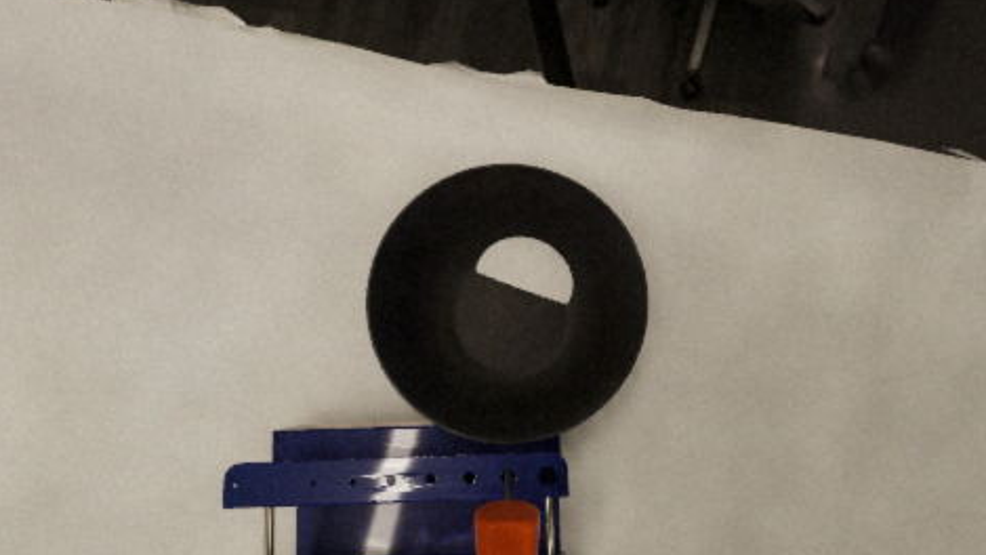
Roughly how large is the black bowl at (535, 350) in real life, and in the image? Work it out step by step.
Actual span ≈ 17.4 cm
Edge pixels: (366, 303), (647, 303)
Span in pixels = 647 - 366 = 281 px
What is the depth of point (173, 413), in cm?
32.2
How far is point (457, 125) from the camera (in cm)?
32.3
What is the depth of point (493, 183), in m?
0.284
